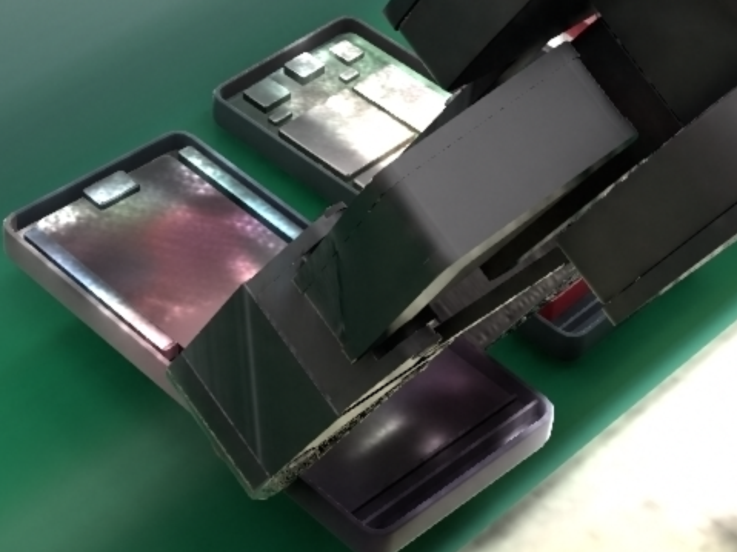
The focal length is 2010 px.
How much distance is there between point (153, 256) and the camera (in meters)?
0.41

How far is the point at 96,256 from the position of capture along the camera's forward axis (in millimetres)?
410

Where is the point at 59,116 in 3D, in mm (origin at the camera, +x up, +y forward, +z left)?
(38, 481, 74)

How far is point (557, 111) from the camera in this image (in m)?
0.26

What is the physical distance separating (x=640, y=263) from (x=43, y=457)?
7.15 inches

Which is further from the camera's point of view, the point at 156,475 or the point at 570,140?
the point at 156,475

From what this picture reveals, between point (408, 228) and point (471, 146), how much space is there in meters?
0.01

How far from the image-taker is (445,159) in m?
0.26

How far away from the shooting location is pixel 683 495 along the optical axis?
0.40m

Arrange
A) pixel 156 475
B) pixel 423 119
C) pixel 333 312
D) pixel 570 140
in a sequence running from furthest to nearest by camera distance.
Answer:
1. pixel 423 119
2. pixel 156 475
3. pixel 333 312
4. pixel 570 140

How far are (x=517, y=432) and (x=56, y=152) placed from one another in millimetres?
145

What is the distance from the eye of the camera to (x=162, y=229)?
0.42 metres

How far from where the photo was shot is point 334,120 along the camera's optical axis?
0.47 metres

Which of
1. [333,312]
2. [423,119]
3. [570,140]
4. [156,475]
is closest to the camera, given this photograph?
[570,140]

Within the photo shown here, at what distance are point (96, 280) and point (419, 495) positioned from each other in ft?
0.27

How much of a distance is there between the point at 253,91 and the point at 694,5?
0.797ft

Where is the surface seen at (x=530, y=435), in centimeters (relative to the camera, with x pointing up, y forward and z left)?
(-3.0, 38.1, -3.0)

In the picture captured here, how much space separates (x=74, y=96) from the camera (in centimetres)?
48.6

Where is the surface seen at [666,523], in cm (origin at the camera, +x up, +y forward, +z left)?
(-4.8, 38.9, -5.7)

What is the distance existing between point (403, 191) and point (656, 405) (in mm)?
166

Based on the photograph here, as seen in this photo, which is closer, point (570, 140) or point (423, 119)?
point (570, 140)

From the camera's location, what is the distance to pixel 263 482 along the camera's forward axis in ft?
1.07
